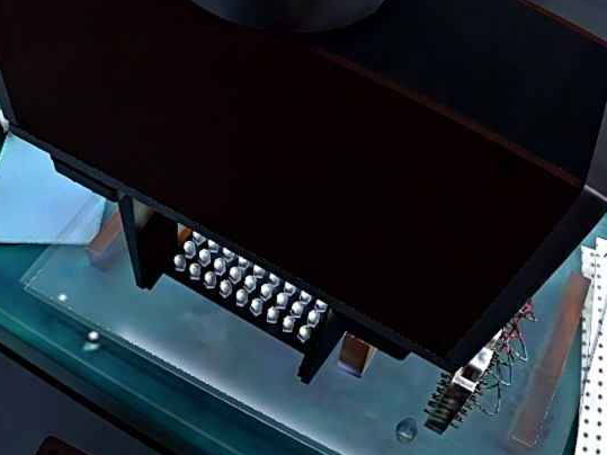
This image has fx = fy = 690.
[INFO] far object the surface at (466, 230) vs the surface at (152, 406): the surface at (152, 406)
[INFO] depth of the surface at (336, 186): 0.15 m
[INFO] measured depth of the surface at (159, 34): 0.13 m
[INFO] the surface at (140, 9) depth value: 0.13 m
[INFO] d(the surface at (502, 251), the surface at (140, 9)): 0.09 m
[INFO] the surface at (525, 127) depth: 0.12 m
